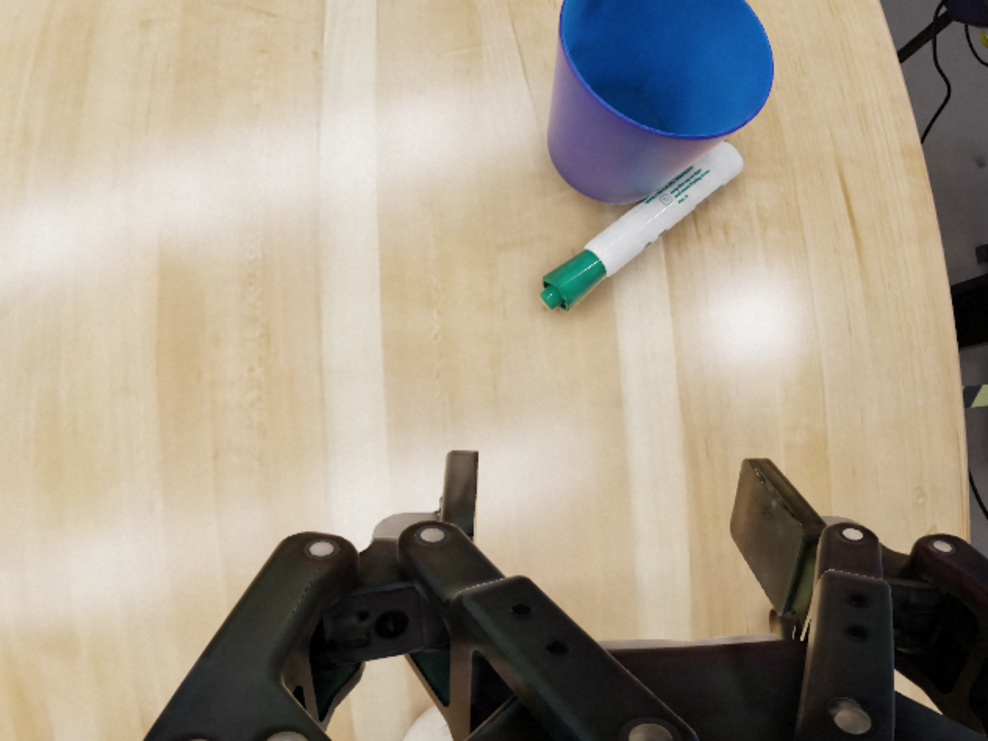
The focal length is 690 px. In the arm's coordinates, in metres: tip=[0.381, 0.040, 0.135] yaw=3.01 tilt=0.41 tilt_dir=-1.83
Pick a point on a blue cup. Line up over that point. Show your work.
Blue cup: at (638, 118)
Where the gripper would land: (531, 467)
Offset right in the image ≈ 0.047 m
Offset up in the image ≈ 0.168 m
Image right, in the arm's axes = (cos(yaw), sin(yaw)) = (cos(3.01), sin(3.01)) = (-0.991, 0.131)
Image up, in the arm's axes = (-sin(yaw), cos(yaw)) = (-0.131, -0.991)
Move = offset right × image right + offset up × image up = 0.047 × (-0.991, 0.131) + 0.168 × (-0.131, -0.991) = (-0.069, -0.160) m
Target = tip + move = (0.381, 0.040) + (-0.069, -0.160) = (0.312, -0.120) m
Length of the move = √((-0.069)² + (-0.160)²) = 0.174 m
Lined up before moving (within 0.02 m)? 0.174 ≥ 0.02, so no
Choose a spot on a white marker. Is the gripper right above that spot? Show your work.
White marker: at (633, 236)
Where the gripper would land: (531, 467)
Offset right in the image ≈ 0.039 m
Offset up in the image ≈ 0.101 m
Image right, in the arm's axes = (cos(yaw), sin(yaw)) = (cos(3.01), sin(3.01)) = (-0.991, 0.131)
Image up, in the arm's axes = (-sin(yaw), cos(yaw)) = (-0.131, -0.991)
Move = offset right × image right + offset up × image up = 0.039 × (-0.991, 0.131) + 0.101 × (-0.131, -0.991) = (-0.052, -0.095) m
Target = tip + move = (0.381, 0.040) + (-0.052, -0.095) = (0.329, -0.055) m
Length of the move = √((-0.052)² + (-0.095)²) = 0.108 m
Lined up (within 0.02 m)? 0.108 ≥ 0.02, so no
